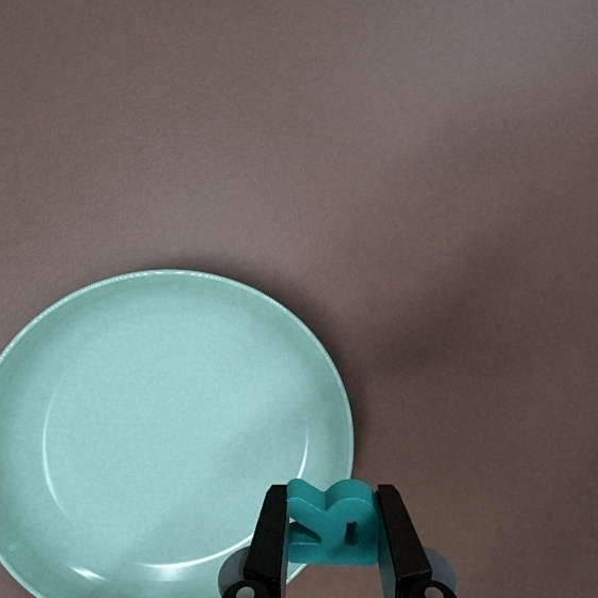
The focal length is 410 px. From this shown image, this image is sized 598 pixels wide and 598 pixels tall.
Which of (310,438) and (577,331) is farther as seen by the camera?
(577,331)

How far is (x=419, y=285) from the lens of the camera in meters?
0.260

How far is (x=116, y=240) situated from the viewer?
0.240 m

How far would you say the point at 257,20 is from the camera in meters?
0.238

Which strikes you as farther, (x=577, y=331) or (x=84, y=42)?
(x=577, y=331)

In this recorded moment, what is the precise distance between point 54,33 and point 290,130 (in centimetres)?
13.7

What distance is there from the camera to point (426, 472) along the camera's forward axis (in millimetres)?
270

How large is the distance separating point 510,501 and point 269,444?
17.1 cm

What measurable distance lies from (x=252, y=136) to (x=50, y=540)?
0.253 meters

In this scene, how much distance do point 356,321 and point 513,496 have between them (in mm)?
163

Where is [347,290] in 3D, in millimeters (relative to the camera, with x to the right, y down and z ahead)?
(30, -5, 256)

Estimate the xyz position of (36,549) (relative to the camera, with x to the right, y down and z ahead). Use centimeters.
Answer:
(-14.1, 13.4, 23.1)

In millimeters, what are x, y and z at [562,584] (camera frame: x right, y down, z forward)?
(184, 200, 287)

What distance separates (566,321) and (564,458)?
0.095 meters

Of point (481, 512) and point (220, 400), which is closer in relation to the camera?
point (220, 400)

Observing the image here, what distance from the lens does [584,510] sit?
0.285 meters

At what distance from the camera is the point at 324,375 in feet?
0.779

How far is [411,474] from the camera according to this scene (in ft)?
0.884

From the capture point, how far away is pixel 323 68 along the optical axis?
24.4 centimetres

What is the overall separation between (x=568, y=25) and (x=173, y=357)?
0.324m

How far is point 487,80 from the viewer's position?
25.4 centimetres
